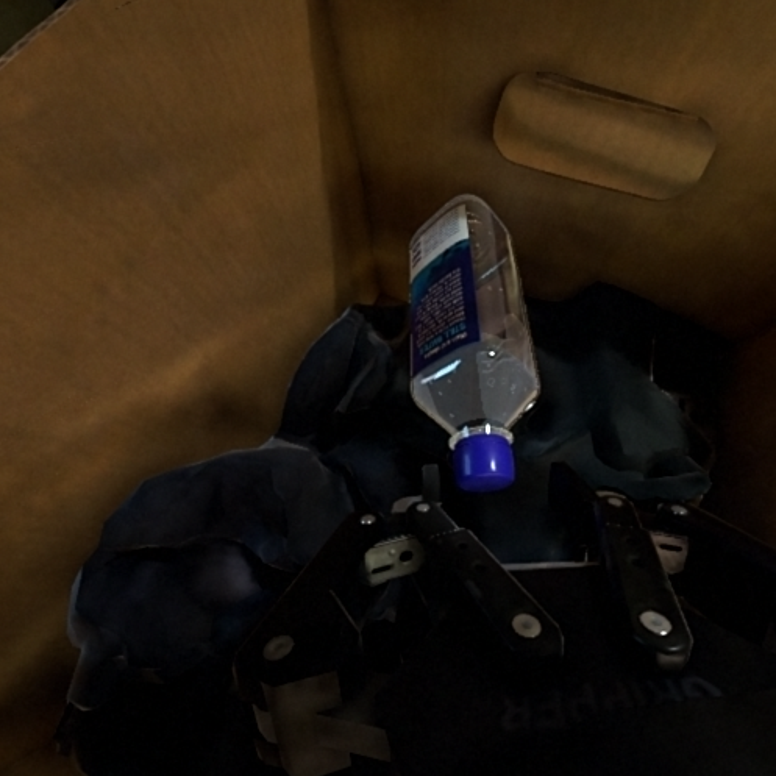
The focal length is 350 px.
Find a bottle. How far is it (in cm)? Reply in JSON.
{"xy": [486, 373], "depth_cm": 16.6}
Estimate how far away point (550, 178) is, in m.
0.21
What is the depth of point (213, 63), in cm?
13.3
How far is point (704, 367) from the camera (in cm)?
26.2
